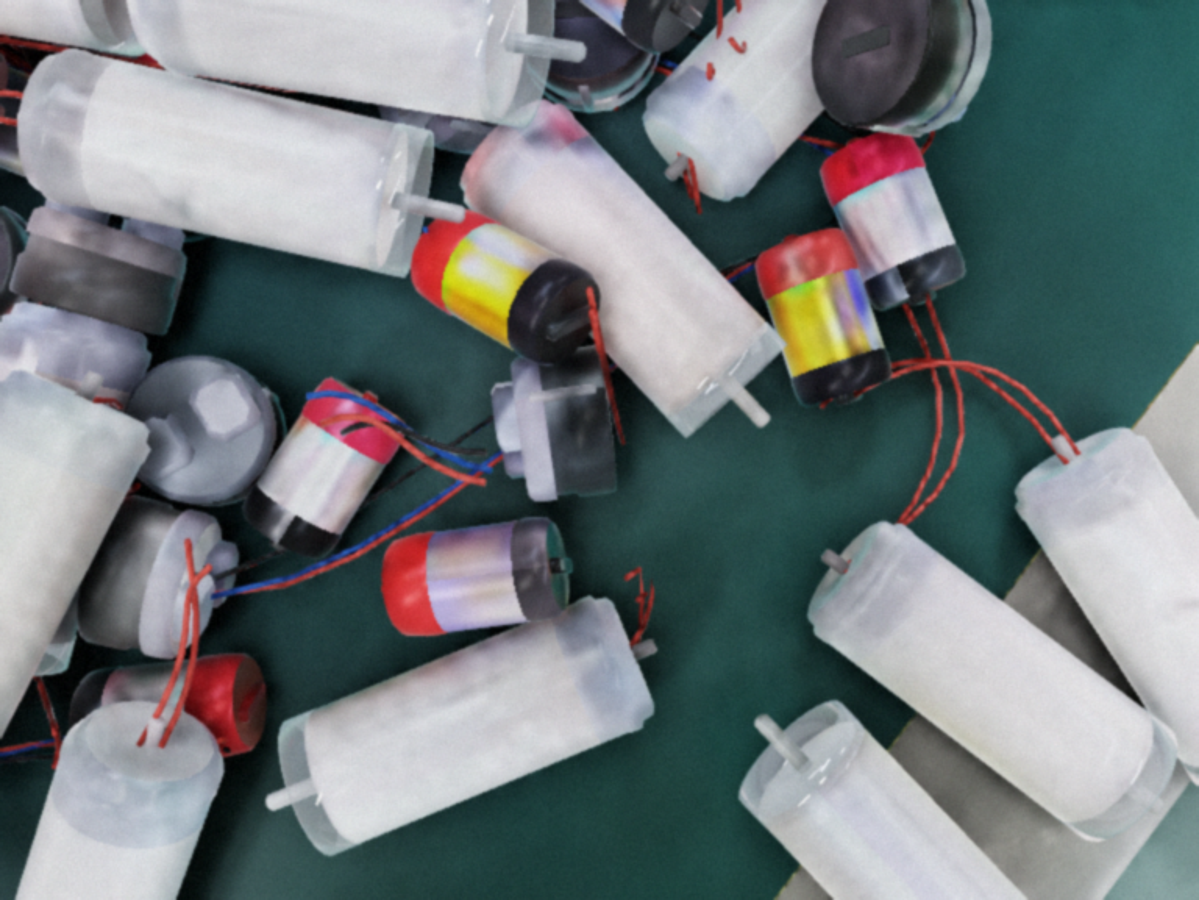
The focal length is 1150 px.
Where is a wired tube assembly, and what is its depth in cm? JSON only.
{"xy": [576, 685], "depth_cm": 15.9}
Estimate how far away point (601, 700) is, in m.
0.159
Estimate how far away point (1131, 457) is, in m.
0.160
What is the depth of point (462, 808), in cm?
17.8
